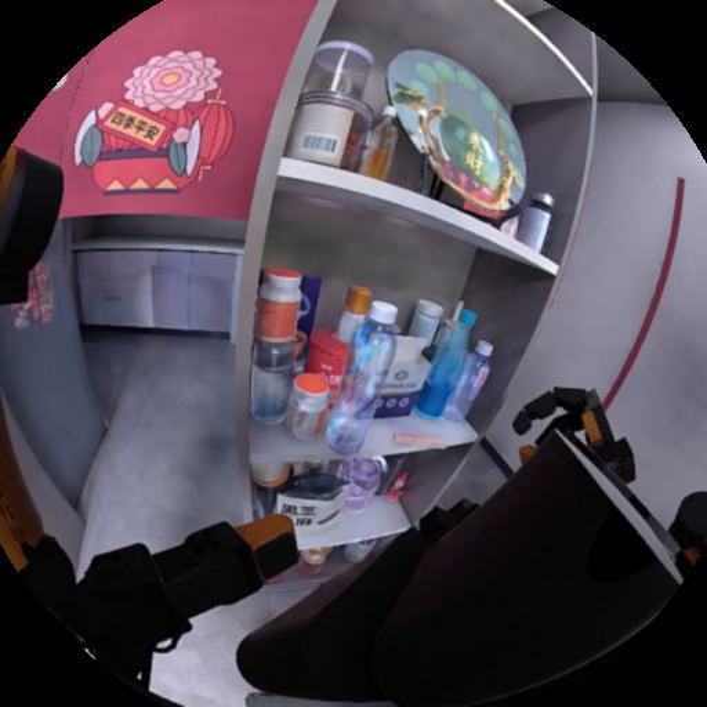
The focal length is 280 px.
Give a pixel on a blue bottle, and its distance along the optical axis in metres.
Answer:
(431, 390), 0.507 metres

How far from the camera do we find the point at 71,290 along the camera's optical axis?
2.340ft

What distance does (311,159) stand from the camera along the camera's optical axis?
0.218 metres

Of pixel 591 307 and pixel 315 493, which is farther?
pixel 591 307

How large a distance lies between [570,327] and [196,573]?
1.790m

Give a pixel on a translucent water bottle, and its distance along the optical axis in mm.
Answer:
(343, 432), 377 mm

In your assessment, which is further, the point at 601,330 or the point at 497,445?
the point at 497,445

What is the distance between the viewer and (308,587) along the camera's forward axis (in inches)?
31.33

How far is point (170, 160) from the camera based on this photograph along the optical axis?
11.56 inches

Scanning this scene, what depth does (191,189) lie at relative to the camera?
1.122 feet

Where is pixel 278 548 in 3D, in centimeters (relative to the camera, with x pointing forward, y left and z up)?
(10.0, 3.4, -8.9)

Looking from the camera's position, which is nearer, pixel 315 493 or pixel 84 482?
pixel 315 493

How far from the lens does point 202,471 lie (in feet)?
3.737

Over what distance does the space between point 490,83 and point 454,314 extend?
0.551 metres

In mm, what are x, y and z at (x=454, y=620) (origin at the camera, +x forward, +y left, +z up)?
(12, -7, -18)

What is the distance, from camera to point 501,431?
5.559 feet

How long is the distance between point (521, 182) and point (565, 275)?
137.5 cm

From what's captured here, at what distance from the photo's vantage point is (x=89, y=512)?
668mm

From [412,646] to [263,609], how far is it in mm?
1172

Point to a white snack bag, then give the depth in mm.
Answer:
(304, 503), 545 mm
